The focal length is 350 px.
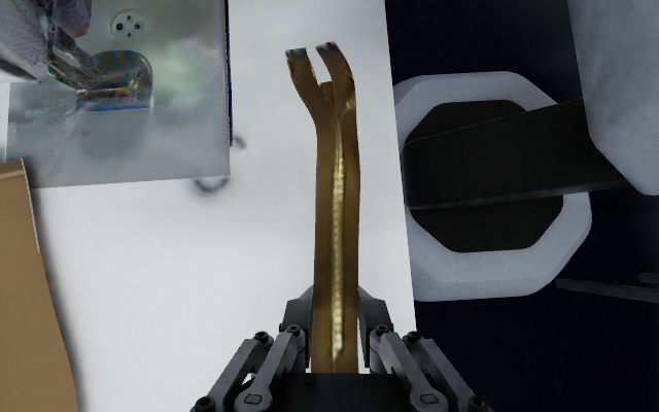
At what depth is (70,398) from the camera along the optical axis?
24.5 cm

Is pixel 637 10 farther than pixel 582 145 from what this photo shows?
No

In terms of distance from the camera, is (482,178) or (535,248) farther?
(535,248)

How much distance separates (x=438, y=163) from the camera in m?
0.63

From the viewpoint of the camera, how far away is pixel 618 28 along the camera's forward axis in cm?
20.5

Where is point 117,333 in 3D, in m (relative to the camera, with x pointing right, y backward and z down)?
(-0.156, -0.259, 0.094)

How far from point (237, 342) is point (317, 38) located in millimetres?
248

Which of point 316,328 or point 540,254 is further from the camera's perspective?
point 540,254

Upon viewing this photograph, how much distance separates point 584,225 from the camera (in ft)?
2.34

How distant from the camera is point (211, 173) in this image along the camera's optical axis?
276mm

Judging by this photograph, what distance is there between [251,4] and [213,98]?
8.8cm

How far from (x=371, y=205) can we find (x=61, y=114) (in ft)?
0.84

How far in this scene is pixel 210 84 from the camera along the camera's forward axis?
0.28 meters

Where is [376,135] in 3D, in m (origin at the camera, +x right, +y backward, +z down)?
(0.037, -0.281, -0.056)

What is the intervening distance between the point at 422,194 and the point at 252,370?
0.56 m

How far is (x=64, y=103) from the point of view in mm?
283

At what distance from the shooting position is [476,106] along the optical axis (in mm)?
735
